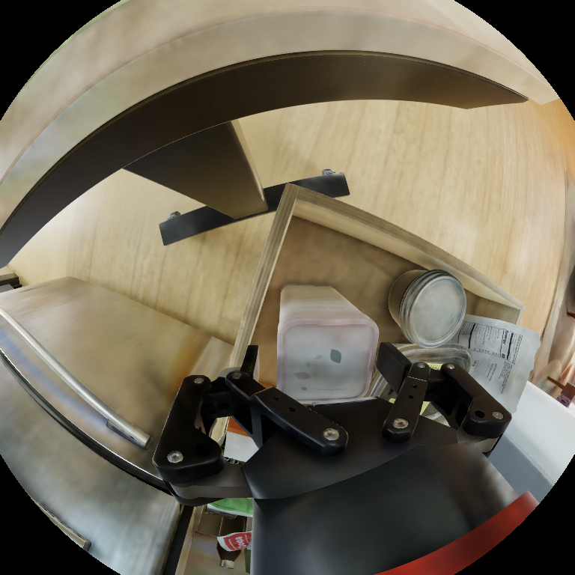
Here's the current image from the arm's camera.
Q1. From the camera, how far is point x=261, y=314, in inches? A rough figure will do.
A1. About 10 in.

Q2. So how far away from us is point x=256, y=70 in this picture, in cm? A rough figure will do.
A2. Estimated at 7 cm.

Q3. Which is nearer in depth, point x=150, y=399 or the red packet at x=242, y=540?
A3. The nearer one is the red packet at x=242, y=540.

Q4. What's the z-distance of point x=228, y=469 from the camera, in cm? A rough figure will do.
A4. I'd estimate 6 cm.

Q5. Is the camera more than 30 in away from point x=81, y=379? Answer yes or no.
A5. No.

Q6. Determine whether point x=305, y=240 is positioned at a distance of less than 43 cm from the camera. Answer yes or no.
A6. Yes.

